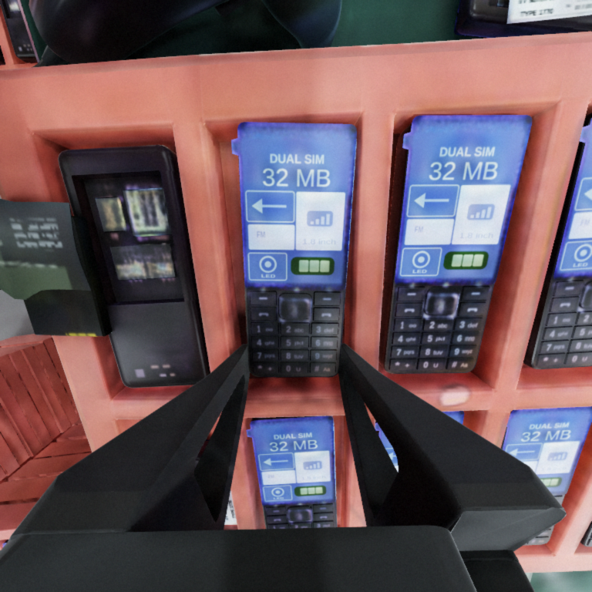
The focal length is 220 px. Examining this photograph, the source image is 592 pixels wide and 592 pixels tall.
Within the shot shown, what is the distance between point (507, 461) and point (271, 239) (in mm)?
93

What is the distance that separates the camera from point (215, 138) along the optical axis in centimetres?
9.5

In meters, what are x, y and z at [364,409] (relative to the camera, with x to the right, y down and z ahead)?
(0.030, 0.049, 0.095)

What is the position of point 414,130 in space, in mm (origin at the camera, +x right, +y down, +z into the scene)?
(45, -63, 84)

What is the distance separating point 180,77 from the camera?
0.079 meters

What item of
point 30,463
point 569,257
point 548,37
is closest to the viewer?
point 548,37

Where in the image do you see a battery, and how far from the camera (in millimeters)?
(48, 264), 93 millimeters

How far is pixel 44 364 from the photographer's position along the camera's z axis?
0.868 meters

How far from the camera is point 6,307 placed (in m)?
0.985

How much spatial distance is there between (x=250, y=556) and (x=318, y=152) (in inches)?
4.35

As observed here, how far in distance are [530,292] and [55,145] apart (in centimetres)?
21.8

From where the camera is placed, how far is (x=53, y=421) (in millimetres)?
881

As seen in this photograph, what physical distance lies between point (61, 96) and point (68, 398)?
1.340 m

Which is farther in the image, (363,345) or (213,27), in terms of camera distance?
(213,27)

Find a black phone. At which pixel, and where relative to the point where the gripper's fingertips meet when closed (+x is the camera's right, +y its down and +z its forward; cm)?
[314, 233], offset (0.9, -5.7, -2.1)

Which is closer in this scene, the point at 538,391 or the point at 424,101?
the point at 424,101

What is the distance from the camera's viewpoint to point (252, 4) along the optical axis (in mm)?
137

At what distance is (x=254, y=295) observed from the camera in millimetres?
101

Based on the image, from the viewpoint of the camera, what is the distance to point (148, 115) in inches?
3.26
